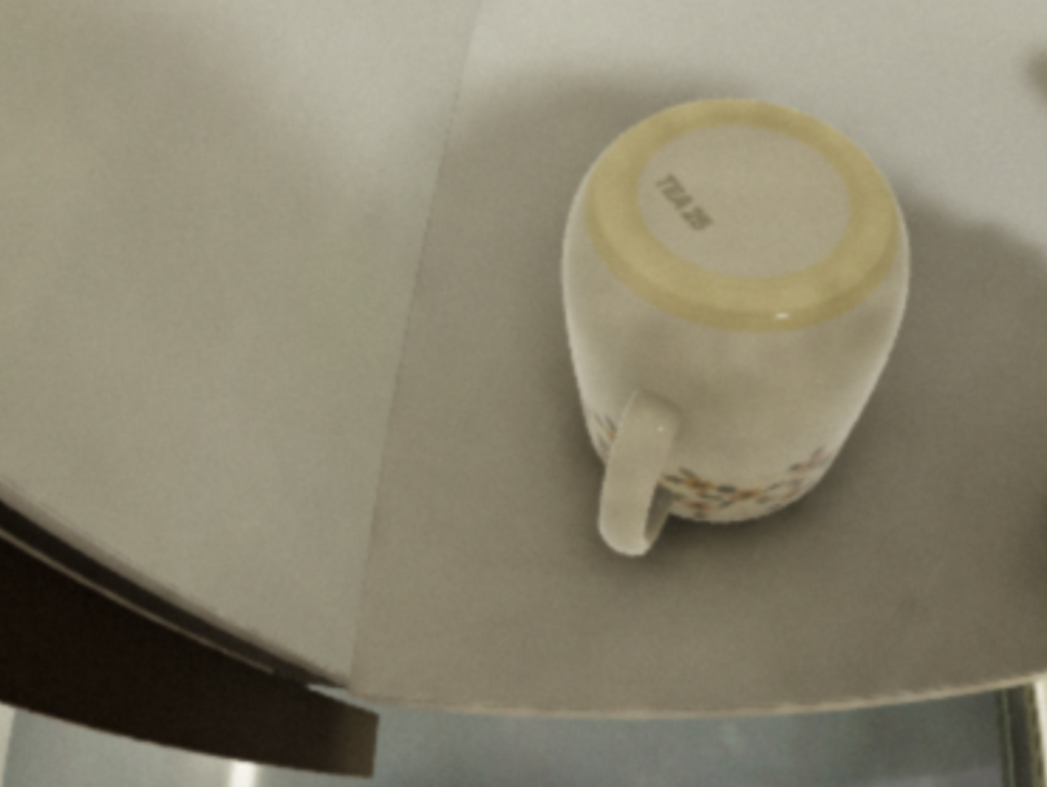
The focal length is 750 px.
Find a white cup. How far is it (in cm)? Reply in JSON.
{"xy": [669, 278], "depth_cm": 10.6}
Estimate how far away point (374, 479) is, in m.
0.17
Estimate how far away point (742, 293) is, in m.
0.10
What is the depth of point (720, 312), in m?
0.10
